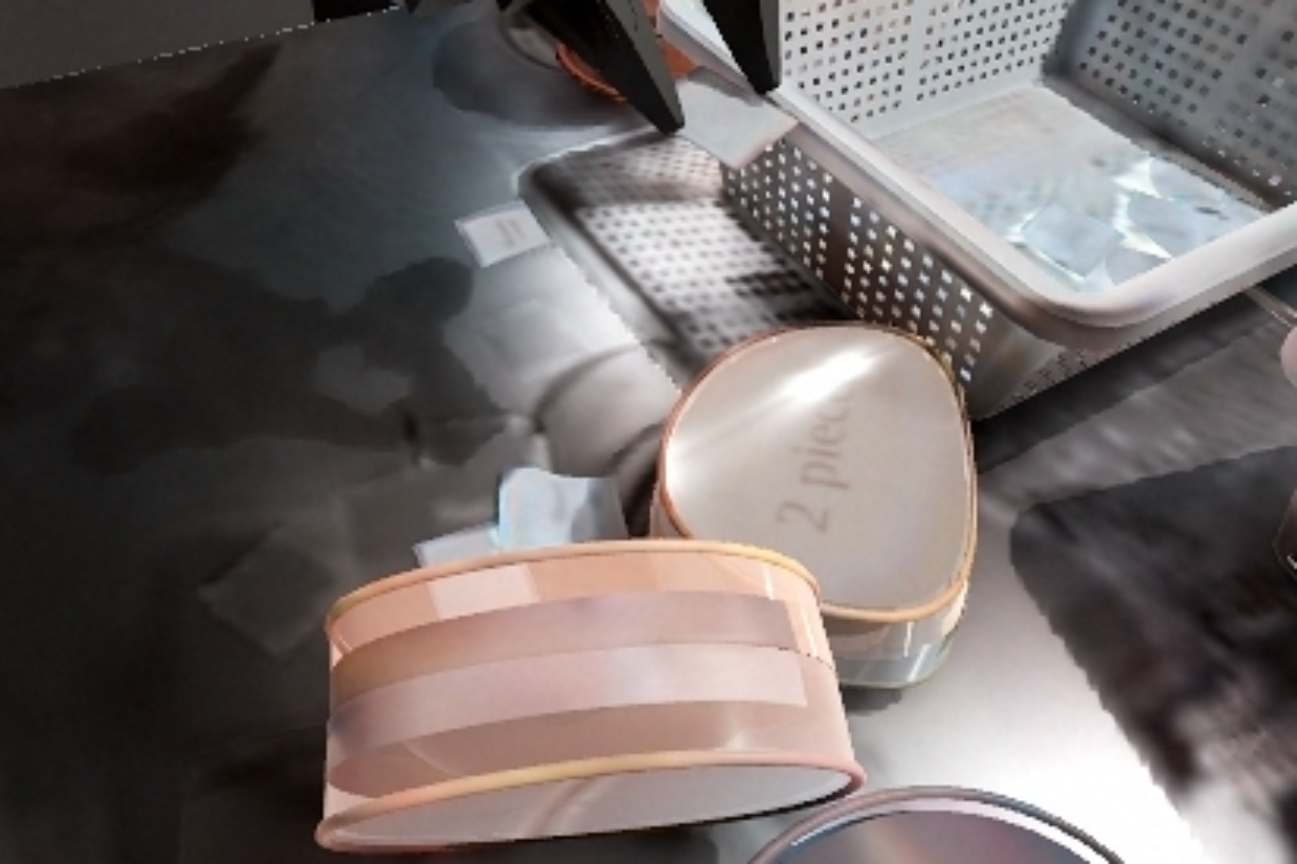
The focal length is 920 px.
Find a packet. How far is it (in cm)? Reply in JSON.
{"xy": [1185, 234], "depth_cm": 57.1}
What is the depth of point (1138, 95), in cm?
68.5
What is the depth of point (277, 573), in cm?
41.0
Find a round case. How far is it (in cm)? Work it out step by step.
Location: (548, 670)
Endpoints: (330, 713), (834, 668)
Apparent size = sqrt((834 - 330)**2 + (713 - 668)**2) = 506 px
Physical size ~ 14.9 cm
Distance from the camera = focal length * physical size / apparent size = 920 * 14.9 / 506 = 27.1 cm
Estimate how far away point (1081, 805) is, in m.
0.354
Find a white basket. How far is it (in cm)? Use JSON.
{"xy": [871, 196], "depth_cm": 41.3}
